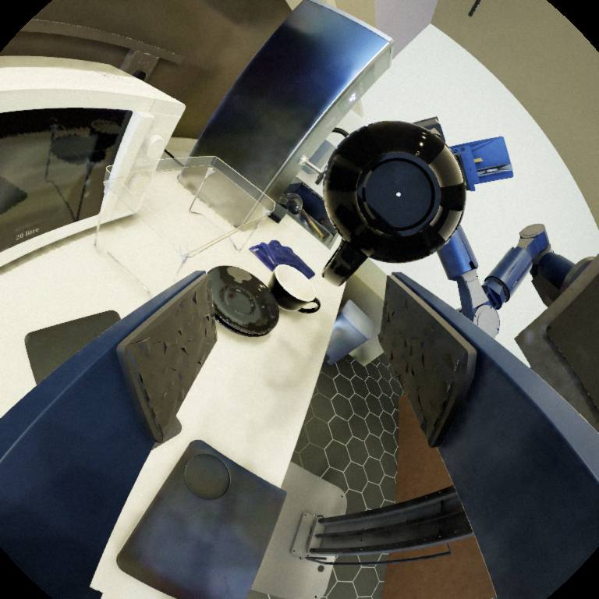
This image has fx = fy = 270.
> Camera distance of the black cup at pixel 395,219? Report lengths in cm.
Roughly 13.3 cm.
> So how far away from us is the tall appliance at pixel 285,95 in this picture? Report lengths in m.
Roughly 0.504 m.
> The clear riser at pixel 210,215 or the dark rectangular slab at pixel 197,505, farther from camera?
Farther: the clear riser
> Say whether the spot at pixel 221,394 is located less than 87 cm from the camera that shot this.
Yes.
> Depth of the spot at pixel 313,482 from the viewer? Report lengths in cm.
I'd estimate 86.8 cm.
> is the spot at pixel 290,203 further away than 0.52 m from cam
Yes.
